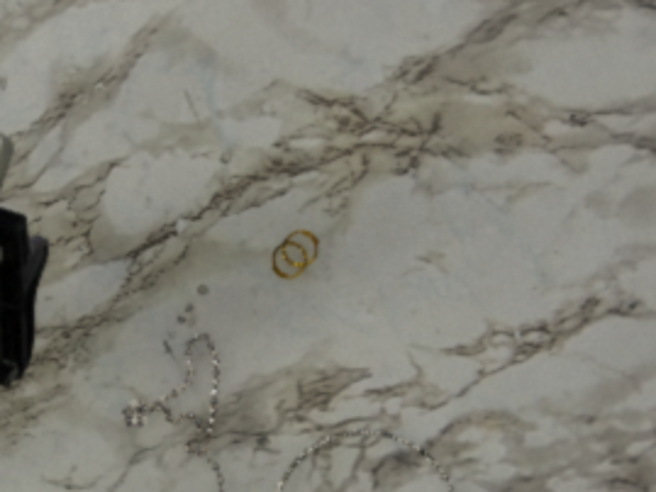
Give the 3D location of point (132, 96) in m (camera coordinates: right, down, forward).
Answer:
(-0.105, -0.081, 1.449)

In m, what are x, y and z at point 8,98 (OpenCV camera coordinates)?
(-0.175, -0.081, 1.467)

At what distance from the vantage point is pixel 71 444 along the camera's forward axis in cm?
142.5

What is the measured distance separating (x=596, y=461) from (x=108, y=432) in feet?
0.85

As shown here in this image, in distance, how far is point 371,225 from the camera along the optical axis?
140.4cm

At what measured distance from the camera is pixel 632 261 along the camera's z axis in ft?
4.48

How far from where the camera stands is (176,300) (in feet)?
4.67

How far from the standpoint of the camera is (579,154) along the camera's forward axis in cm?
138.2

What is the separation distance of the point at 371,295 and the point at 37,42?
0.783 feet

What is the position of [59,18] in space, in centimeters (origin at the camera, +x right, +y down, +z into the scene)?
(-14.7, -12.5, 146.7)

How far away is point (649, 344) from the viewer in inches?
53.44

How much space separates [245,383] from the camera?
1407mm

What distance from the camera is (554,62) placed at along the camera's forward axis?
139.3cm

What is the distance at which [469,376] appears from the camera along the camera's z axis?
137.8 cm

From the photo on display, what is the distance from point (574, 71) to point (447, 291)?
0.13 m

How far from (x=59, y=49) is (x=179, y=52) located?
6.9cm
